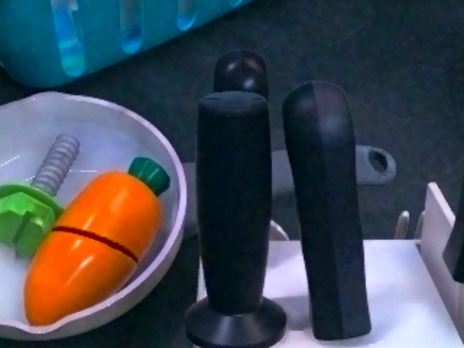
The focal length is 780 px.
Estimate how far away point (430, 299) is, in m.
0.19
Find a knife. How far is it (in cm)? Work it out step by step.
Location: (327, 260)
Edge pixels: (311, 80), (347, 339)
Size in pixels = √((347 - 311)² + (339 - 80)²) = 261 px
Actual size ≈ 5.5 cm
Depth = focal length · actual size / size in pixels = 780 · 5.5 / 261 = 16.4 cm
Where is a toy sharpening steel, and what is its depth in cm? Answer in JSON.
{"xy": [239, 322], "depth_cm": 16.8}
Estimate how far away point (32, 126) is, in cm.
36.1
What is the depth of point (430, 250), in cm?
20.4
